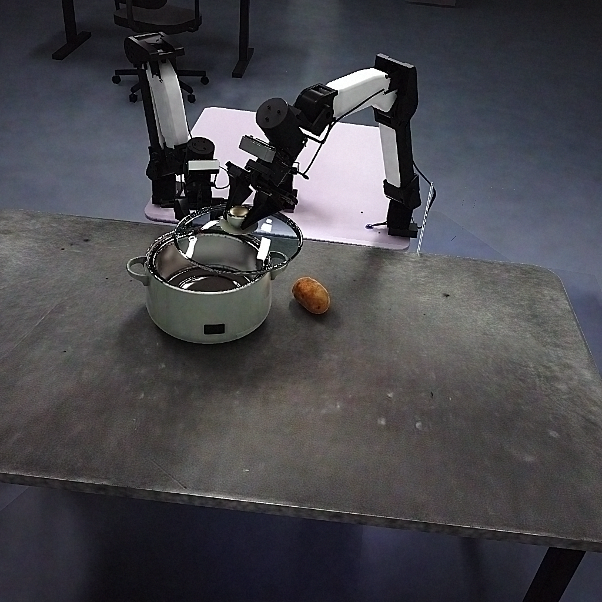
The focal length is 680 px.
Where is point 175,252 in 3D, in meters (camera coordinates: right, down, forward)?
(-0.253, -0.098, 1.360)

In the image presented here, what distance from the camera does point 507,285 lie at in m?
1.536

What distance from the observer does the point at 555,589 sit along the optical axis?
46.90 inches

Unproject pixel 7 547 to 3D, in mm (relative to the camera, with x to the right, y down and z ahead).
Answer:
(-755, 634, 1737)

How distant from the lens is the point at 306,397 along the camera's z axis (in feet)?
3.920

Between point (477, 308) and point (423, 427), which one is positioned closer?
point (423, 427)

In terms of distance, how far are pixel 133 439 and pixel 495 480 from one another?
58.2 cm

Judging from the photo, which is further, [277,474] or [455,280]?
[455,280]

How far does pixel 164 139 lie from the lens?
5.239 ft

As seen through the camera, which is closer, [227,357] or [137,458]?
[137,458]

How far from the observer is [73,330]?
50.95 inches

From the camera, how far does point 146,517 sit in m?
1.840

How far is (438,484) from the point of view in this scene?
41.74 inches

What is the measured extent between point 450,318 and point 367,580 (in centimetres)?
76.7

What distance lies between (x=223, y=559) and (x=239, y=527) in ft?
0.347

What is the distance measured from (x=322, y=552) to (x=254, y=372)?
788mm

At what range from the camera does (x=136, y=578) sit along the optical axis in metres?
1.696

